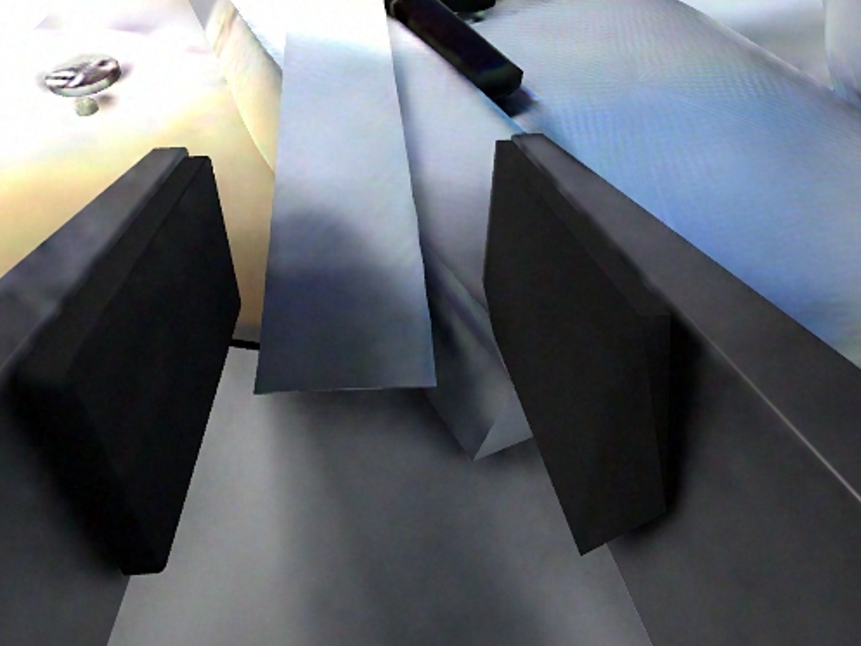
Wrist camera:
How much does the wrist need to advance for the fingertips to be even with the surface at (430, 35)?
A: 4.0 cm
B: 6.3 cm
B: 6.3 cm
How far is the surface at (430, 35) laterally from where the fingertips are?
1.8 cm to the right
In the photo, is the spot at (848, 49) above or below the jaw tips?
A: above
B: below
A: above
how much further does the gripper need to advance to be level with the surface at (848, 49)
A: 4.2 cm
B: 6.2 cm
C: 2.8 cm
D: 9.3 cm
A: 4.2 cm
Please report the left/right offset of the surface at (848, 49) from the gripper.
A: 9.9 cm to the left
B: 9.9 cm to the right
B: 9.9 cm to the right
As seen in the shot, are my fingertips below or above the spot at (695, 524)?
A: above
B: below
A: above
